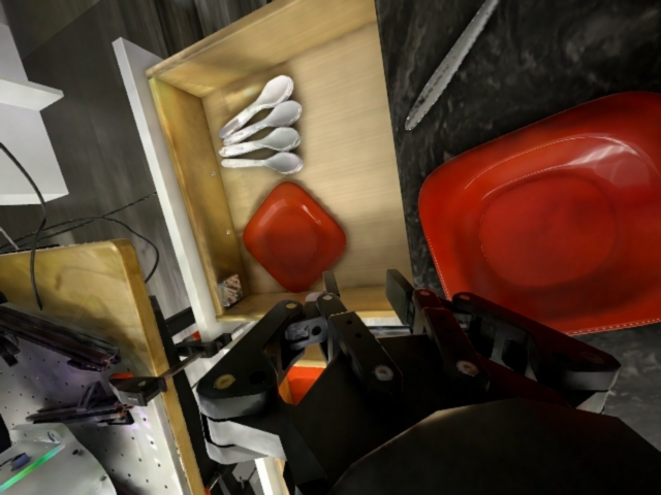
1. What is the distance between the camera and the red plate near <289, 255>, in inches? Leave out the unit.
16.7
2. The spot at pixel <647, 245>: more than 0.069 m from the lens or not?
yes
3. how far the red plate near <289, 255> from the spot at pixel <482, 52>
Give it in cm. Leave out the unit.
34.4
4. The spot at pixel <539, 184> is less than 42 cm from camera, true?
yes
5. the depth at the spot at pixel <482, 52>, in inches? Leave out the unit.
6.6
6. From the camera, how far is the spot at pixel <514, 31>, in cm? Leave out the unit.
16.1
